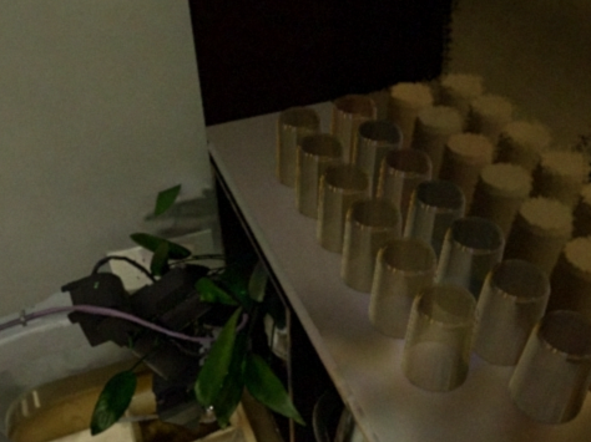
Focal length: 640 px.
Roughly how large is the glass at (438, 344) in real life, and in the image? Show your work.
Physical span ~ 10.5 cm
Opposite edges: (429, 390), (452, 283)
Span in pixels = sqrt((452 - 429)**2 + (390 - 283)**2) = 109 px
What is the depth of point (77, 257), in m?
1.036
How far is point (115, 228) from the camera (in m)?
1.027
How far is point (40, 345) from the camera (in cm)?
76.8
